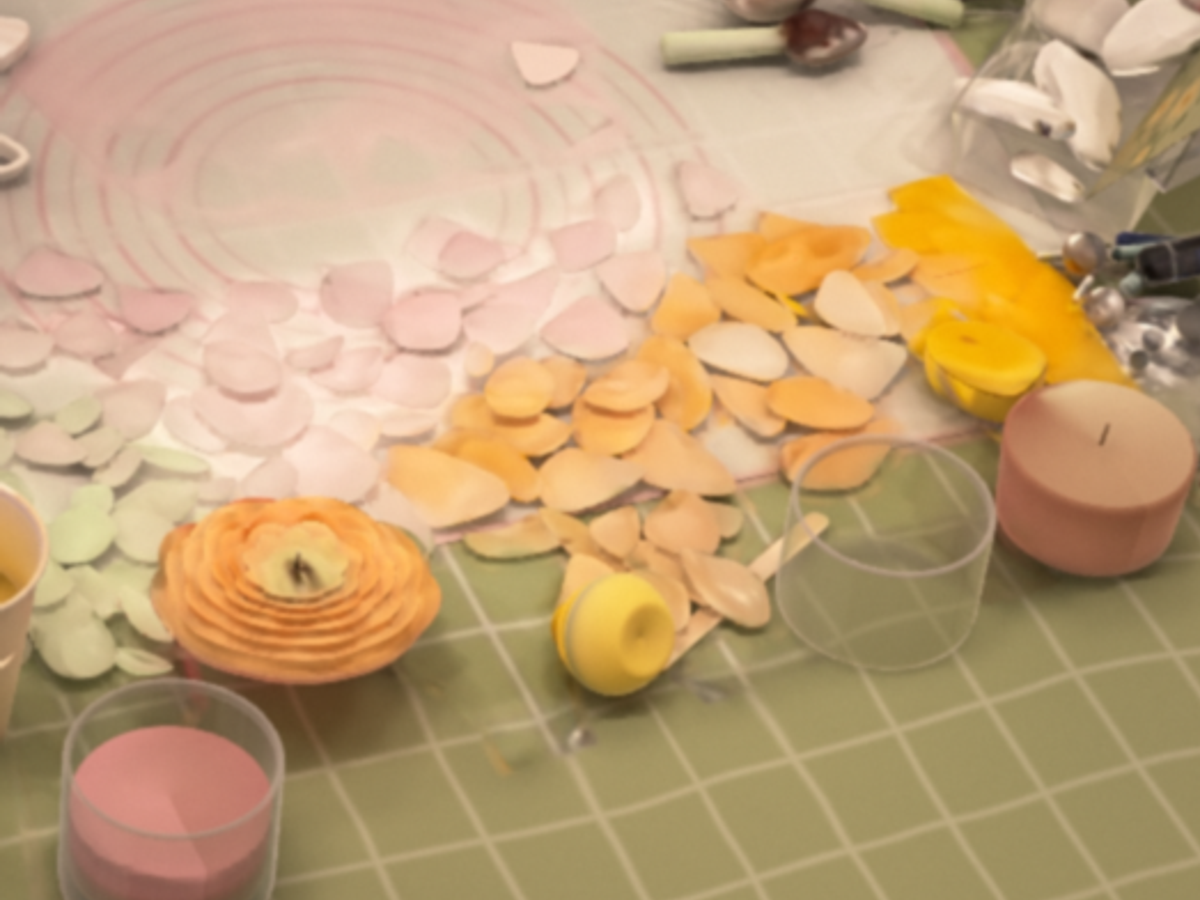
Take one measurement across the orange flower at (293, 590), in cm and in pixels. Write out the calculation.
Real size ≈ 10.4 cm
Edges: (149, 590), (439, 590)
Apparent size = 439 − 149 = 290 px
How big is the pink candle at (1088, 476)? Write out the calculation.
Real size ≈ 7.2 cm
Edges: (1000, 447), (1181, 507)
Apparent size = √((1181 − 1000)² + (507 − 447)²) = 191 px
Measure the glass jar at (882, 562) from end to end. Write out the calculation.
Real size ≈ 9.1 cm
Edges: (862, 665), (907, 436)
Apparent size = √((907 − 862)² + (665 − 436)²) = 233 px
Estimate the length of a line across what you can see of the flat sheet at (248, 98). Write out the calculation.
Real size ≈ 23.3 cm
Edges: (66, 136), (584, 29)
Apparent size = √((584 − 66)² + (136 − 29)²) = 529 px
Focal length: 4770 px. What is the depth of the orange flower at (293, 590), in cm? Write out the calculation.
Distance from the camera = focal length × real size / apparent size = 4770 × 10.4 / 290 = 171.1 cm
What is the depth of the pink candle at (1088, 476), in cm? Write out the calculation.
Distance from the camera = focal length × real size / apparent size = 4770 × 7.2 / 191 = 179.8 cm
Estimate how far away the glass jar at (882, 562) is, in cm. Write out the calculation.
Distance from the camera = focal length × real size / apparent size = 4770 × 9.1 / 233 = 186.3 cm
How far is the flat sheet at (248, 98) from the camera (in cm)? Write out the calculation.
Distance from the camera = focal length × real size / apparent size = 4770 × 23.3 / 529 = 210.1 cm
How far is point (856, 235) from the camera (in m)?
1.954
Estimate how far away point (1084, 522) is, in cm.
180.0
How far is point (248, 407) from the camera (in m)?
1.828
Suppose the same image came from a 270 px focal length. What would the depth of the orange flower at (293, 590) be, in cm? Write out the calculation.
Distance from the camera = focal length × real size / apparent size = 270 × 10.4 / 290 = 9.7 cm
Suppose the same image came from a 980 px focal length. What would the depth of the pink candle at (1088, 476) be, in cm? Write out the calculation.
Distance from the camera = focal length × real size / apparent size = 980 × 7.2 / 191 = 36.9 cm
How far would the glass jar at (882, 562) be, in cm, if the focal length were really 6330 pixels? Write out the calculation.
Distance from the camera = focal length × real size / apparent size = 6330 × 9.1 / 233 = 247.2 cm
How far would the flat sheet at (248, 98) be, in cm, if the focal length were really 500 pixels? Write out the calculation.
Distance from the camera = focal length × real size / apparent size = 500 × 23.3 / 529 = 22.0 cm
